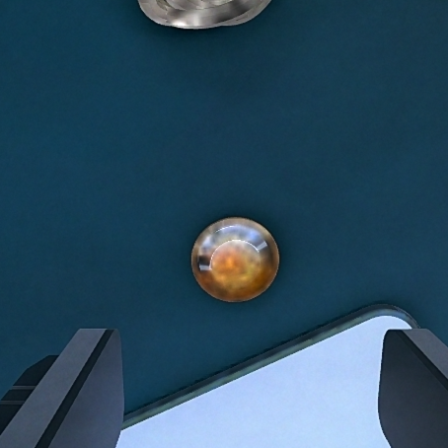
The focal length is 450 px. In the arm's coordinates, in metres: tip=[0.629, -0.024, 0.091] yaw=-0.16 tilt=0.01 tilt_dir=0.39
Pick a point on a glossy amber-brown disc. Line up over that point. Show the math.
Glossy amber-brown disc: at (231, 272)
Spot straight below the gripper: (236, 274)
Error right in the picture ≈ -0.002 m
Error up in the picture ≈ 0.001 m
Picture right, in the arm's axes = (cos(yaw), sin(yaw)) = (cos(-0.16), sin(-0.16)) = (0.987, -0.159)
Picture up, in the arm's axes = (-sin(yaw), cos(yaw)) = (0.159, 0.987)
Move = error right × picture right + error up × picture up = -0.002 × (0.987, -0.159) + 0.001 × (0.159, 0.987) = (-0.002, 0.001) m
Target = tip + move = (0.629, -0.024) + (-0.002, 0.001) = (0.627, -0.023) m
Distance to move = √((-0.002)² + 0.001²) = 0.002 m
Lined up to begin with (within 0.02 m)? 0.002 < 0.02, so yes
